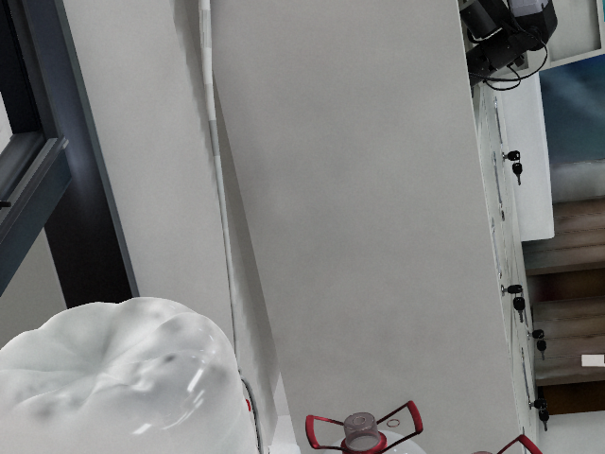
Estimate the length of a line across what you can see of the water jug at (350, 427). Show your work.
True size ≈ 21.0 cm
Edge pixels: (305, 427), (423, 427)
Size in pixels = 423 - 305 = 118 px
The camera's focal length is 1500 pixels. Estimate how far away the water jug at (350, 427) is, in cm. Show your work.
Depth = focal length · true size / size in pixels = 1500 · 21.0 / 118 = 266.9 cm
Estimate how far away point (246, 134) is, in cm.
257.9
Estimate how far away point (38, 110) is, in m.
2.510
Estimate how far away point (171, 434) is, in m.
1.294
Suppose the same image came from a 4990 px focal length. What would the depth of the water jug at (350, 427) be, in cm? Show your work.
Depth = focal length · true size / size in pixels = 4990 · 21.0 / 118 = 888.1 cm
